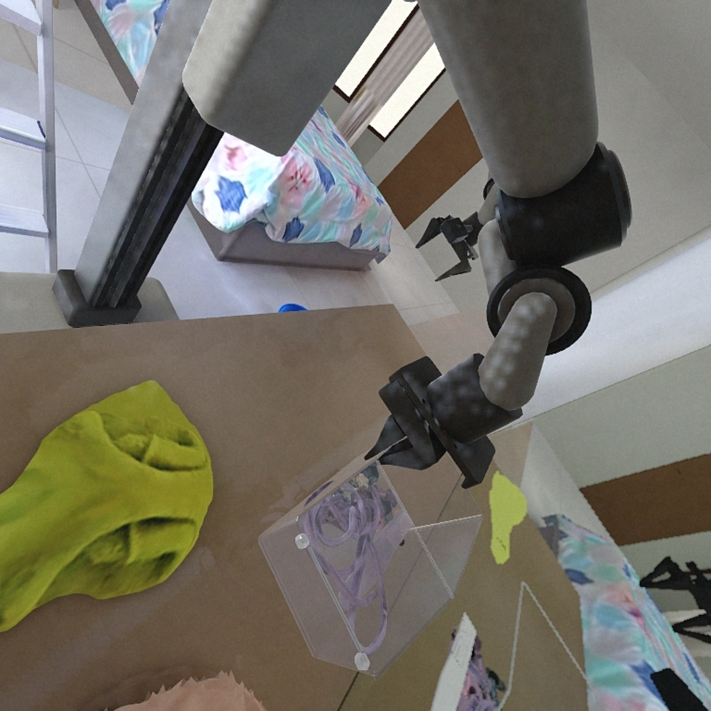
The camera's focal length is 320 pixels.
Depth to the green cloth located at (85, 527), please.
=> About 20.4 cm.
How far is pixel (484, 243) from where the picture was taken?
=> Roughly 22.2 cm.
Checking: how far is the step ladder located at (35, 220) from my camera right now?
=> Roughly 91.3 cm from the viewpoint.
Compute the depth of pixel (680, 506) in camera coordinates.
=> It's roughly 27.8 cm from the lens.
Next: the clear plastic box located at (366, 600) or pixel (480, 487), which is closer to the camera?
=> The clear plastic box located at (366, 600) sits closer.
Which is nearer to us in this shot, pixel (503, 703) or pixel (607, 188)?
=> The closer one is pixel (607, 188).
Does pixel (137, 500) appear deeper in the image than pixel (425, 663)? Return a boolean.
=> False
